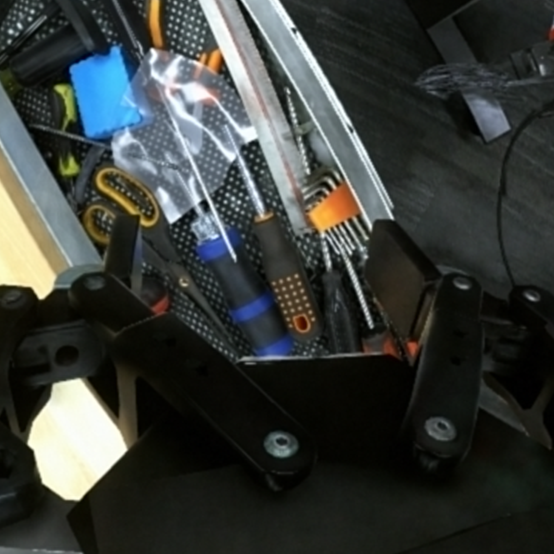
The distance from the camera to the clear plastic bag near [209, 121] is 13.8 inches.
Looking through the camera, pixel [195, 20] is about 13.8 inches away.
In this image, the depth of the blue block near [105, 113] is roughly 13.6 inches.
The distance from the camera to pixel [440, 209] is 44.2 inches.
